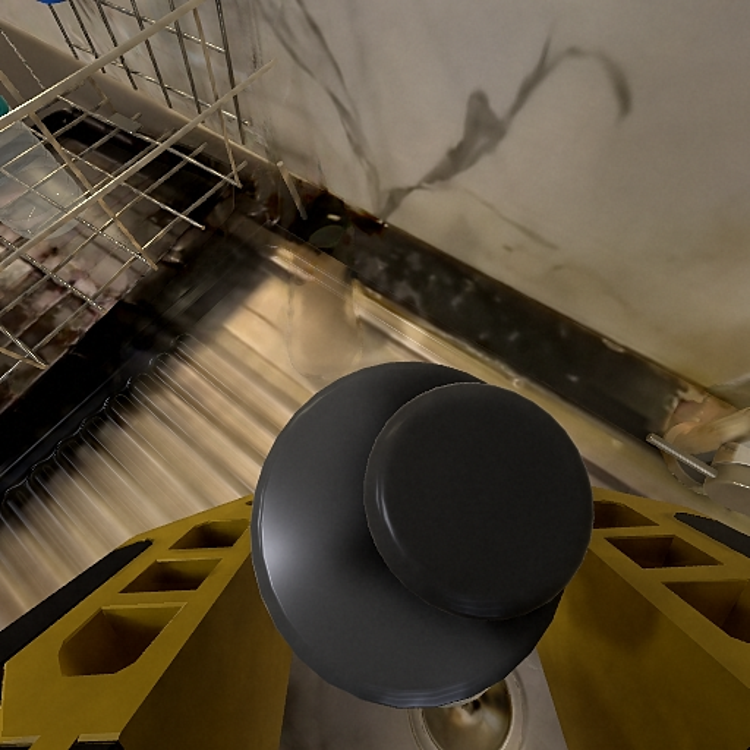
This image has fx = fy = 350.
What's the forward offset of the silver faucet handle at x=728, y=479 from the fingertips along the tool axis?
7.7 centimeters more.
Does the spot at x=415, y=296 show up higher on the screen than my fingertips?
Yes.
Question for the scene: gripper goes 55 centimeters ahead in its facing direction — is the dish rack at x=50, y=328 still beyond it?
no
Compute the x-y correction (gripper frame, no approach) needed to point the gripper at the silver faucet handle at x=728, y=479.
Aligning the claw with the silver faucet handle at x=728, y=479 in the gripper's frame takes 18.6 centimeters to the right and 6.6 centimeters down.
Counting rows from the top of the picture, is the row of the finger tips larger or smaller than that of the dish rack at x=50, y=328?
The row number is larger for the finger tips.
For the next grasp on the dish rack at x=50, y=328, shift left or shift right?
Left, judging by the image.
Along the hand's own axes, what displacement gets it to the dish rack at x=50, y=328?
Move 28.3 centimeters to the left, 2.7 centimeters down and 22.2 centimeters forward.
